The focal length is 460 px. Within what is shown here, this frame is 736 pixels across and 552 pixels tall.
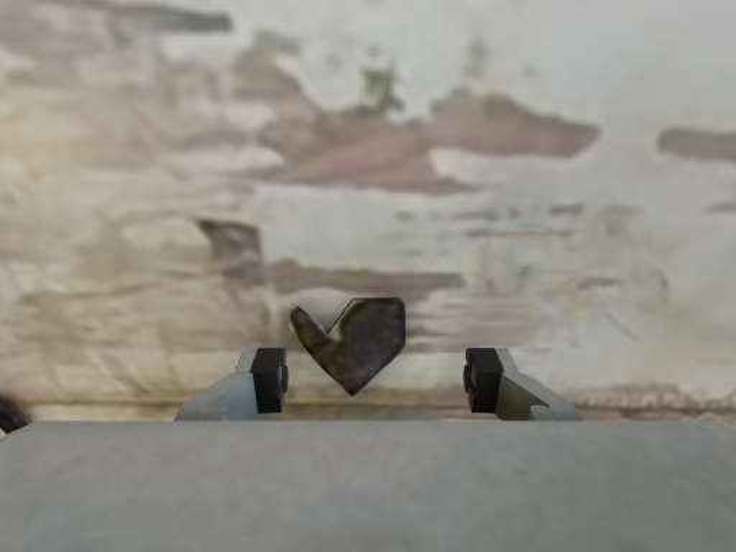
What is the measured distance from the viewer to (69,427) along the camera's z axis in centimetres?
11.9

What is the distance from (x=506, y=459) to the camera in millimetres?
109

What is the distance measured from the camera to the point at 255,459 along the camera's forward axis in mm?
109

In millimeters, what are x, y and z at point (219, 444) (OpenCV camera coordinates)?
(-36, 41, 113)

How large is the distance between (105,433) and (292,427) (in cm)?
4.7

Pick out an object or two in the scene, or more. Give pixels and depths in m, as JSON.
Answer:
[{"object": "dark angular scrap", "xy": [364, 331], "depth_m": 0.193}]

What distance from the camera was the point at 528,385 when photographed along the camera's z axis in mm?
146

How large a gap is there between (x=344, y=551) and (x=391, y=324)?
10.7 centimetres

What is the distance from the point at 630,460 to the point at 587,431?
0.44 inches

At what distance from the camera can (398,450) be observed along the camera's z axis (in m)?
0.111

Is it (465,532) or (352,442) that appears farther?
(352,442)

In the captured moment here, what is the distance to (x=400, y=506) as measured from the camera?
0.098m

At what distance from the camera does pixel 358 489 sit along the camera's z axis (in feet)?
0.335

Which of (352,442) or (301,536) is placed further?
(352,442)

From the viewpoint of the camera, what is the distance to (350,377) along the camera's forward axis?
0.666 feet

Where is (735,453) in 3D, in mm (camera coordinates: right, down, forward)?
(89, 43, 111)

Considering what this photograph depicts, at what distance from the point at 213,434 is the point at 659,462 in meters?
0.108
